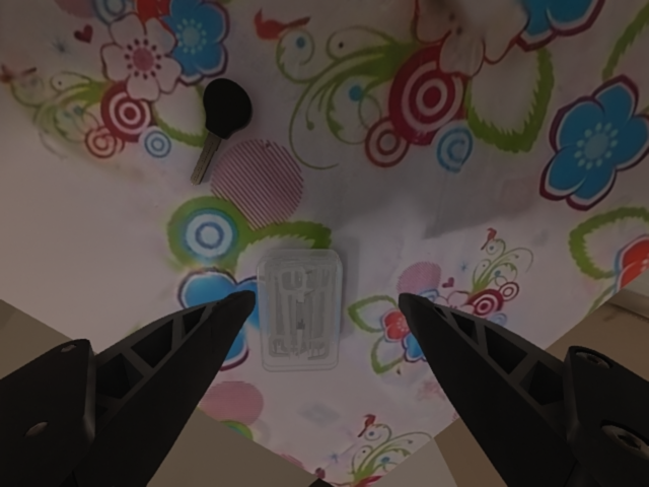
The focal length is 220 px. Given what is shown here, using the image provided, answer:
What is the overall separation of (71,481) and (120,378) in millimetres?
28

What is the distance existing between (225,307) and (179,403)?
1.31 inches

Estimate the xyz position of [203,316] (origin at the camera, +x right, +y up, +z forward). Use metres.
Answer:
(-0.044, -0.026, 0.081)

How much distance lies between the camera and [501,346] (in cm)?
7.1

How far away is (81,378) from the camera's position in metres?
0.045

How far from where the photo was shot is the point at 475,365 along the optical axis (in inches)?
2.51

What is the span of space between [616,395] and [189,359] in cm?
10.1

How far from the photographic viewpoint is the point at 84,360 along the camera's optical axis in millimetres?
50

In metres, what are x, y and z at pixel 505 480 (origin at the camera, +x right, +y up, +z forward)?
(0.044, -0.058, 0.054)

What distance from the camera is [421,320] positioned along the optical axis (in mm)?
97

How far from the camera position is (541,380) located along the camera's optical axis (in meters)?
0.060

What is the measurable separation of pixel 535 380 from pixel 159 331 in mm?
114

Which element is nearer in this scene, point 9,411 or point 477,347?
point 9,411

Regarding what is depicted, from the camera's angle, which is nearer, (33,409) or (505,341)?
(33,409)

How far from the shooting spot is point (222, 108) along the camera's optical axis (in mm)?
131

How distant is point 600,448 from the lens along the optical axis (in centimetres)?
3.5
